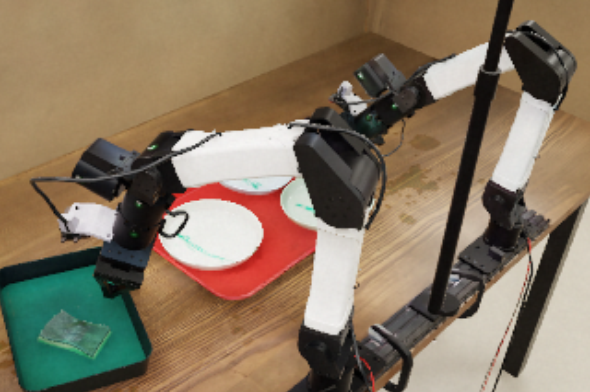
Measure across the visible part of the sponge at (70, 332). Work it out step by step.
Physical size ≈ 9.3 cm
Edge pixels: (46, 324), (104, 344)
Apparent size = √((104 - 46)² + (344 - 324)²) = 61 px
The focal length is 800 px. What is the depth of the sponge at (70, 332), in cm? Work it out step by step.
Depth = focal length · physical size / apparent size = 800 · 9.3 / 61 = 122.0 cm
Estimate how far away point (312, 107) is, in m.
1.895
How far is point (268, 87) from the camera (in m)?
1.943
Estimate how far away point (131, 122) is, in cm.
171.7
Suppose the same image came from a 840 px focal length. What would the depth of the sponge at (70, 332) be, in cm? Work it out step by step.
Depth = focal length · physical size / apparent size = 840 · 9.3 / 61 = 128.1 cm
